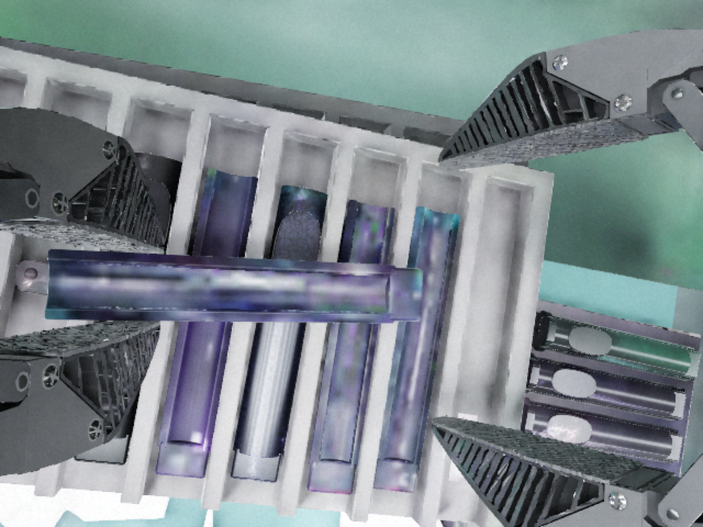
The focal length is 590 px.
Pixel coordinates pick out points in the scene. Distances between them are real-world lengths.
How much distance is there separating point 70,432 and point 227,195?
141mm

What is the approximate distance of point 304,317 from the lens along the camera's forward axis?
8.40 inches

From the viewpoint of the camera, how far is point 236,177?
0.857 ft

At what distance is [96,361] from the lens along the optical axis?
14.7 cm

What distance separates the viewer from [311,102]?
0.925 ft

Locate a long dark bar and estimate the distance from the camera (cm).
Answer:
(170,278), 20.1 cm

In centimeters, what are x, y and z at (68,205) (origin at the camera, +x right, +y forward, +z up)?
(-6.4, 13.4, 1.3)

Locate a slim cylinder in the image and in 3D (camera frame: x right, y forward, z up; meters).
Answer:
(614,348), at (0.194, 0.438, -0.063)

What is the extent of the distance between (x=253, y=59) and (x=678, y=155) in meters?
0.39

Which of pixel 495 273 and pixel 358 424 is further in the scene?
pixel 495 273

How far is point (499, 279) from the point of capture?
0.29 meters

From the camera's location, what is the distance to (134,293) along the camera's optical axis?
19.7 centimetres

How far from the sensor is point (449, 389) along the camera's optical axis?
0.896ft

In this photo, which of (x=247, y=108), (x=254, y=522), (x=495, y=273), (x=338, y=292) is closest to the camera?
(x=338, y=292)

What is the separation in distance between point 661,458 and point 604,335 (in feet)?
0.35

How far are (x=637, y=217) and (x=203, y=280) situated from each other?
0.45 metres

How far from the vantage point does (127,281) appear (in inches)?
7.74

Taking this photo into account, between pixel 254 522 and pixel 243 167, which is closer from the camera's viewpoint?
pixel 243 167

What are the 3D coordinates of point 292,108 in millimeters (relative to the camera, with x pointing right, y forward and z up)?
(-28, 281, 73)
